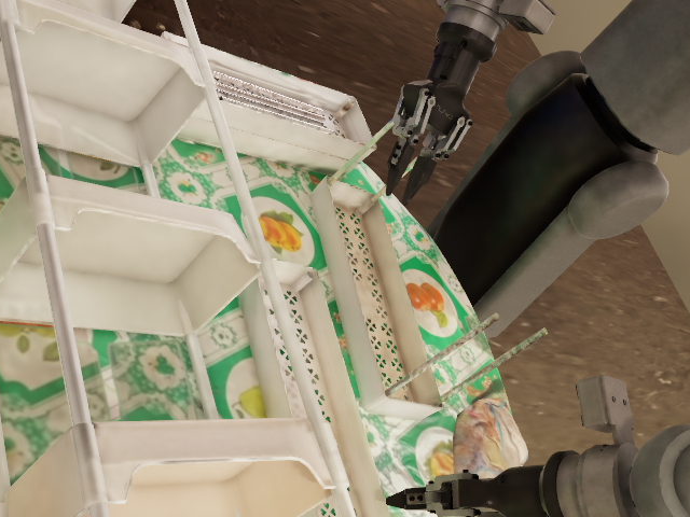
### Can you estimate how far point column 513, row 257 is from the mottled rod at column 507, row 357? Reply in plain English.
Point column 513, row 257 lies at a distance from the mottled rod at column 507, row 357 of about 18 inches.

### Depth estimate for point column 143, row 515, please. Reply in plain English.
In camera coordinates, point column 143, row 515 has a depth of 29 inches.

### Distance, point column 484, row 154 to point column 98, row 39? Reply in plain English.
The Euclidean distance from point column 484, row 154 to point column 98, row 39 measures 29 inches.

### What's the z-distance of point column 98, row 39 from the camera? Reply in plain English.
Point column 98, row 39 sits 35 inches from the camera.

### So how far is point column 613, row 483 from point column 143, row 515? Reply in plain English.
In the real scene, point column 613, row 483 and point column 143, row 515 are separated by 15 inches, point to point.

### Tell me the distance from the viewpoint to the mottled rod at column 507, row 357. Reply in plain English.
The distance between the camera and the mottled rod at column 507, row 357 comes out to 39 inches.

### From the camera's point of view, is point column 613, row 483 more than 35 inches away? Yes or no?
no

